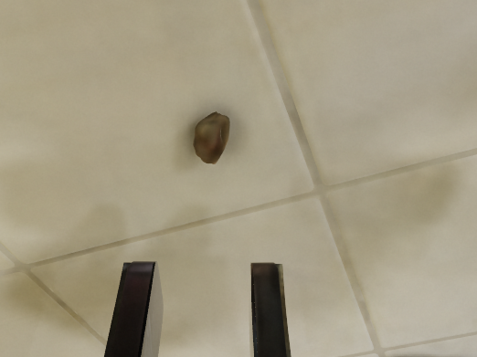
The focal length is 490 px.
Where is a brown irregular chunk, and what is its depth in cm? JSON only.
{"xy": [210, 150], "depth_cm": 13.3}
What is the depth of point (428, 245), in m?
0.17
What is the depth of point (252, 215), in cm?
16.3
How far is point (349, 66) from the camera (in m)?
0.13
